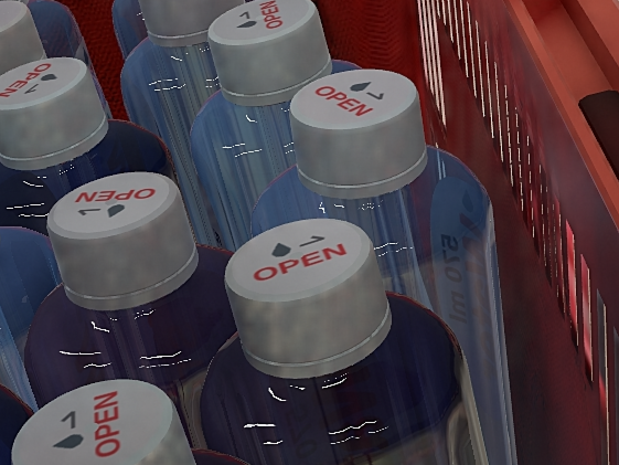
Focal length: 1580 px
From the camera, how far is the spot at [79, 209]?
Roughly 363 mm from the viewpoint.
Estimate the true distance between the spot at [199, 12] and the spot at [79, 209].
I get 132 mm.
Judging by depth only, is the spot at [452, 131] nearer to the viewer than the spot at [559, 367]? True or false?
False.
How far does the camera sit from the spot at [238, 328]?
That's 327 mm.
